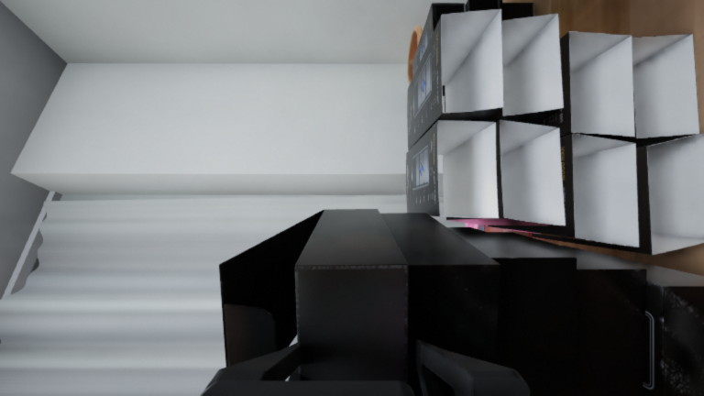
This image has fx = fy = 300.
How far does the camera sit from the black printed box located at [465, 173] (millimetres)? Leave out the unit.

390

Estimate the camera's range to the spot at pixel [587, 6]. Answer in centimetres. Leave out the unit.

42.3

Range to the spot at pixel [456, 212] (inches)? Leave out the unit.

16.7

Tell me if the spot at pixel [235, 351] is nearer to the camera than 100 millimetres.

No.

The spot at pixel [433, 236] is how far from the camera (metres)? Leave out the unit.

0.242

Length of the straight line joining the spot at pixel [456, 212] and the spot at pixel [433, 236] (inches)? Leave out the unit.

7.9

